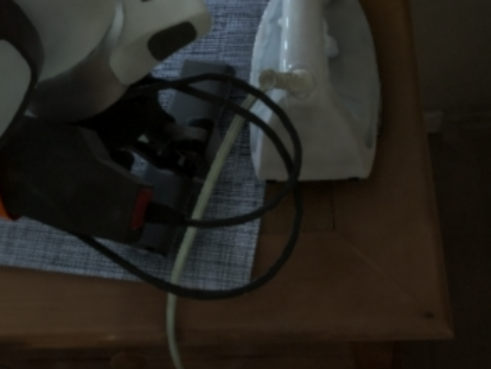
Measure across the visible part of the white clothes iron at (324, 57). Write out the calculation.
Actual size: about 11.0 cm
Opposite edges: (253, 57), (378, 57)
Size in pixels = 378 - 253 = 125 px
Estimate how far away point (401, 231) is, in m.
0.524
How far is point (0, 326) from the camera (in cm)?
56.6
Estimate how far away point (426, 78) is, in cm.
107.7
